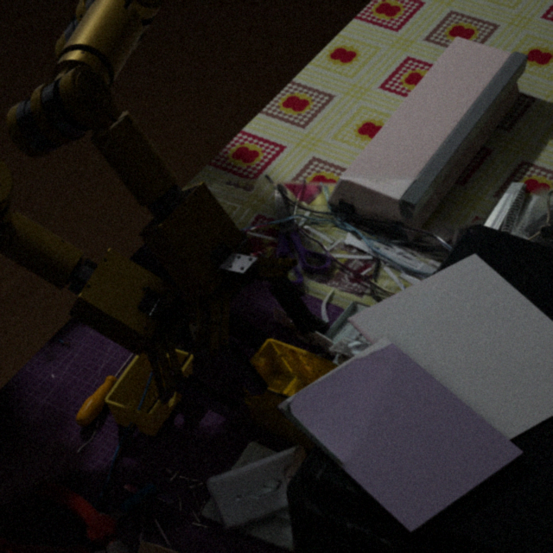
Which one is closer to the lens, the white machine seen at (435, 156) or the spot at pixel (301, 538), in this image?
the spot at pixel (301, 538)
Tell me how far into the scene the lilac notebook seen at (416, 453) sits, measured from the camera.
roughly 169 cm
What depth does the camera see the cover plate seen at (251, 482) at?
roughly 187 cm
How far from the camera would you say the spot at pixel (92, 435) is?
roughly 196 cm
Can you estimate how far the spot at pixel (301, 538) is from the white machine seen at (435, 156)?
roughly 61 cm
In terms of distance from the camera, does the spot at pixel (173, 78) exceed the spot at pixel (401, 445)?
yep
